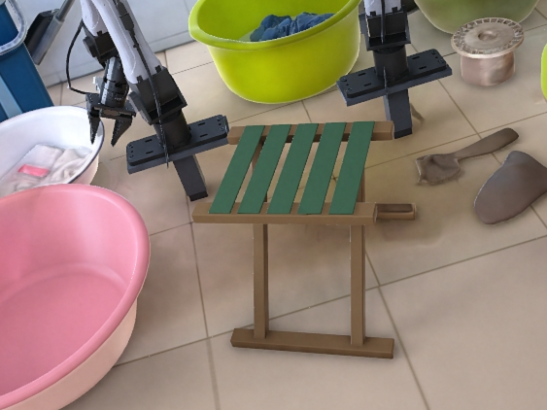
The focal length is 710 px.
- measured depth of the pink tub at pixel (46, 278) (m): 1.40
- the spot at pixel (414, 142) camera distance (m): 1.45
- less depth (the pinkish-brown metallic cylinder at pixel (493, 61) vs the spot at pixel (498, 218)): spot at pixel (498, 218)
- nearest to cam (the folding stool at pixel (352, 200)|the grey-brown slab at pixel (499, 191)): folding stool
- d(the pinkish-brown metallic cylinder at pixel (493, 61), the spot at pixel (400, 181)) (m): 0.35
